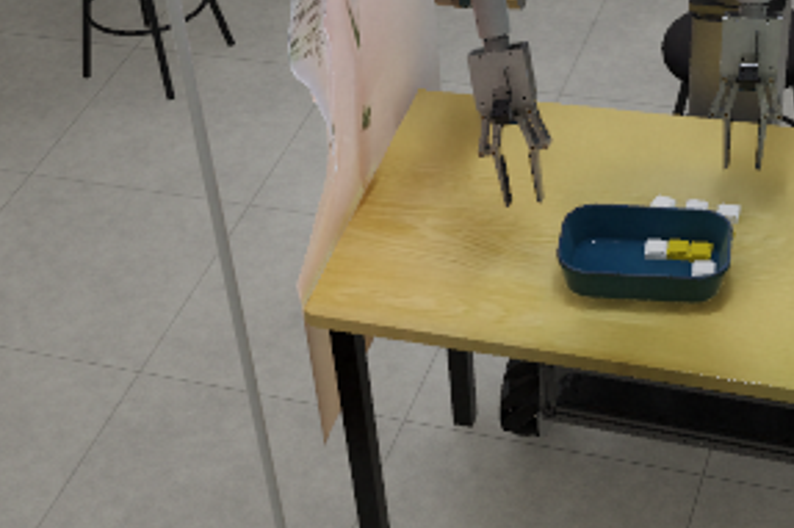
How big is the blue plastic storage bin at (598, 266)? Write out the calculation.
Real size ≈ 24.8 cm
Opposite edges: (556, 249), (730, 257)
Size in the image = √((730 - 556)² + (257 - 249)²) = 174 px
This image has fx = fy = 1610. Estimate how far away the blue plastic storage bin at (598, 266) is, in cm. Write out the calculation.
Distance = focal length · real size / size in the image = 1610 · 24.8 / 174 = 229.5 cm
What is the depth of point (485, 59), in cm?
223.2
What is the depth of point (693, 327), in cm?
225.4
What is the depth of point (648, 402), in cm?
298.2
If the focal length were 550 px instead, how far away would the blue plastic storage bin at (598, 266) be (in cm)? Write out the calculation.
Distance = focal length · real size / size in the image = 550 · 24.8 / 174 = 78.4 cm
